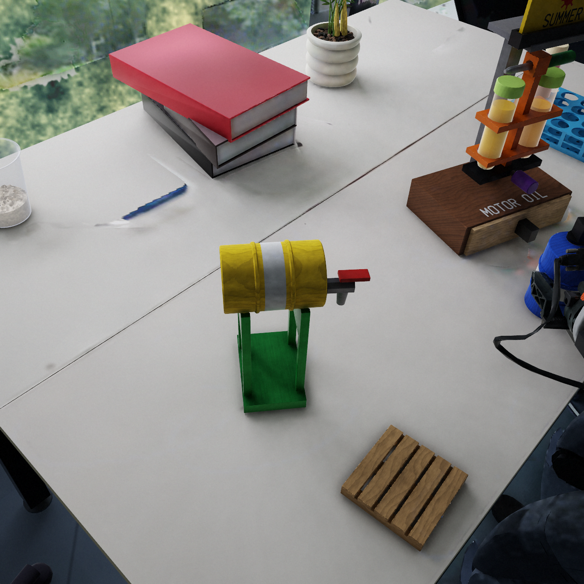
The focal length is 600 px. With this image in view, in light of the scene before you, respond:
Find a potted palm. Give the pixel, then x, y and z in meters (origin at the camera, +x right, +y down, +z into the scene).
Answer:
(336,46), at (0.075, -0.416, 1.025)

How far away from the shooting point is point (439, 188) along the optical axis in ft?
2.618

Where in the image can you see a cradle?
[262, 382]

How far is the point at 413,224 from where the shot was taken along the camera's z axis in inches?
32.16

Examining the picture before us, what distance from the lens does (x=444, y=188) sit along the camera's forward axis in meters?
0.798

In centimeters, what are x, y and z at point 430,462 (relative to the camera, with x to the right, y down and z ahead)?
(12.7, 15.7, 55.6)

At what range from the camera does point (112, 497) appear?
0.531m

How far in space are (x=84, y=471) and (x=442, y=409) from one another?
34.8 centimetres

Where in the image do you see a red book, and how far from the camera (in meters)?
(176, 60), 0.912 meters

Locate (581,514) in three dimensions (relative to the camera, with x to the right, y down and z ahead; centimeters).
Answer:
(33.5, 25.7, 69.8)

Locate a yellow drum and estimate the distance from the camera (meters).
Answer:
(284,278), 0.504 meters

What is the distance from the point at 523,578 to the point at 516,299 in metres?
0.388

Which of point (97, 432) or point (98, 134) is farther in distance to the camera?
point (98, 134)

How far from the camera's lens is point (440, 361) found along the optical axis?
2.137 ft

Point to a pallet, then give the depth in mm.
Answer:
[408,477], 540 mm

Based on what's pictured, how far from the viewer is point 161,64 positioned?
0.901 metres

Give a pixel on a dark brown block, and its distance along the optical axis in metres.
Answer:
(503, 190), 0.800 metres

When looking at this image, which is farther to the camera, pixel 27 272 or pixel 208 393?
pixel 27 272

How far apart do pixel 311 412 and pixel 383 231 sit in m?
0.303

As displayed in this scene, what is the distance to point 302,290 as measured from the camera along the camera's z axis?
50.9cm

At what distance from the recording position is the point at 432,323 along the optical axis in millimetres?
690

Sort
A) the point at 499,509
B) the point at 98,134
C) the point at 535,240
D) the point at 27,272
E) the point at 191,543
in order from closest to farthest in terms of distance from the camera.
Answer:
1. the point at 191,543
2. the point at 27,272
3. the point at 535,240
4. the point at 98,134
5. the point at 499,509

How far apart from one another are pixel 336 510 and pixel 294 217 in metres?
0.411
